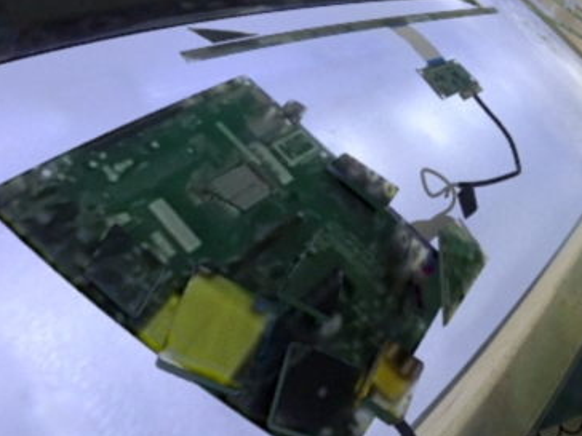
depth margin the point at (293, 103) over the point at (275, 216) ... 2.1in
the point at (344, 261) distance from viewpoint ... 10.4in
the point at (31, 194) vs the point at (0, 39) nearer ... the point at (31, 194)
